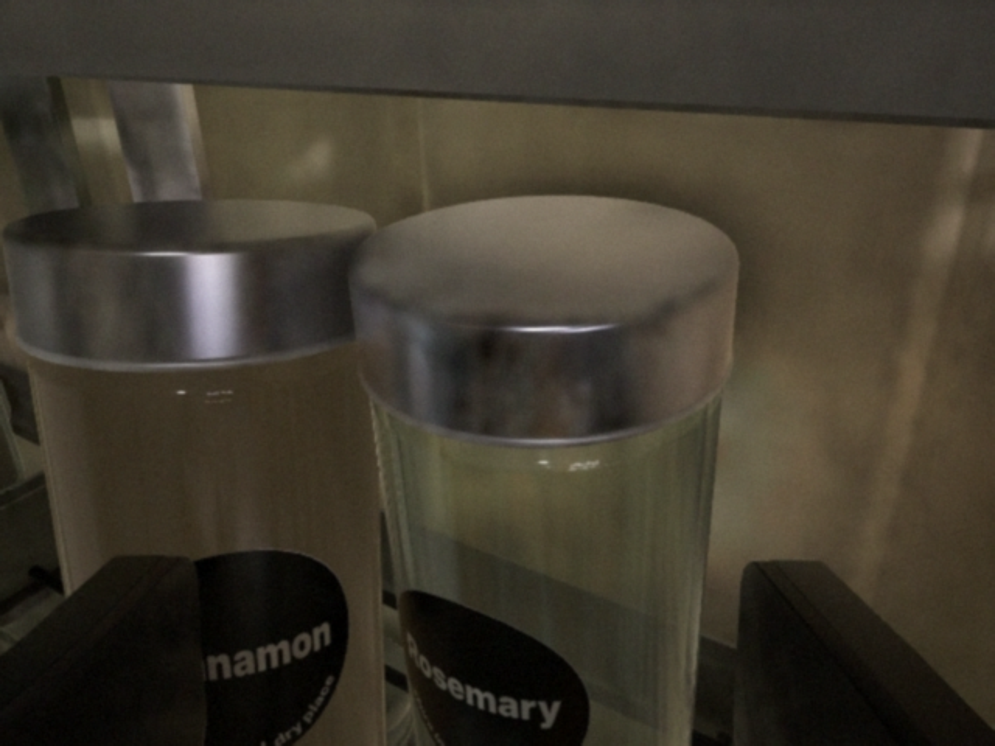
On which side, left or right, of the fingers is pixel <205, 101>?

left

Gripper-to-pixel <423, 117> alignment offset, please. Use cm. Leave out the unit. Count right and down as positive.

-0.9, -6.0

How far in front of the tool tip does pixel <423, 117> sit along the approach axis, ignoring sideways offset, in cm? Leave out the unit.

6.0

fingertips to pixel <205, 101>, forward component along the approach axis only, in cm? Leave out the unit.

8.9

Relative to the claw's center line in the wrist camera, how far up or down is pixel <837, 285>, in cm? Leave out the unit. Use signs: + is down.

-3.5

gripper pushed 5.6 centimetres where it points... still short of pixel <837, 285>?

no

